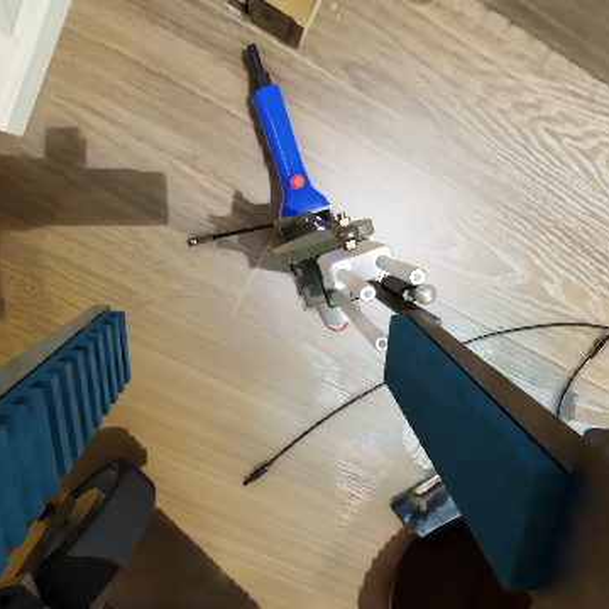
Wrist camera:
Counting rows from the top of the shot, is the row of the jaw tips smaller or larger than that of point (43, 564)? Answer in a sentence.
The row number is smaller for the jaw tips.
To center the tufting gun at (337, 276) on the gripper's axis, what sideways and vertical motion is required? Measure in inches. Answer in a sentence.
You'd move 1.6 inches right and 0.6 inches down.
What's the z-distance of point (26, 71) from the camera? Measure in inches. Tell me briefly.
Approximately 13.9 inches.
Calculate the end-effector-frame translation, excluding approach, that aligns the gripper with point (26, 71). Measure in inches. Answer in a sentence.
Slide 8.3 inches left and 4.8 inches up.
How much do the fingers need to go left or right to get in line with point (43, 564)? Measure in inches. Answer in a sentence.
My estimate is 7.5 inches left.
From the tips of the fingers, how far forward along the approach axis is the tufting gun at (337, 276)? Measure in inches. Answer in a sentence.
It's 5.0 inches.
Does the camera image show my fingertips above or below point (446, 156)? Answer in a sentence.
The fingertips appear below point (446, 156) in the camera image.
